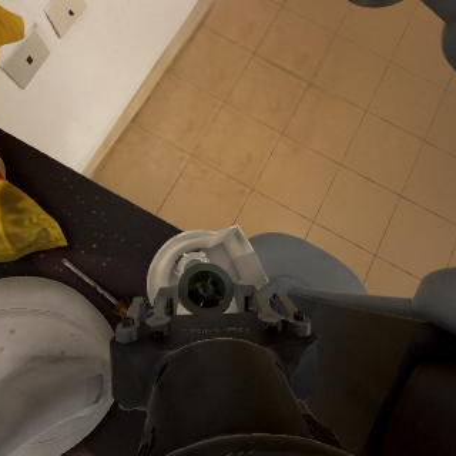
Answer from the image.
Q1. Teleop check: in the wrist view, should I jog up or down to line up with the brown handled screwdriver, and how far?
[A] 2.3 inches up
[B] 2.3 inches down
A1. B

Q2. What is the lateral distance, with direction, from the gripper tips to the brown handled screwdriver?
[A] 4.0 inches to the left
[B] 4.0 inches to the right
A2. A

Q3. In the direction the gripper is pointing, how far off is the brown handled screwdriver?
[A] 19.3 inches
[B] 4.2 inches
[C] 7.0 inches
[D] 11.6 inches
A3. B

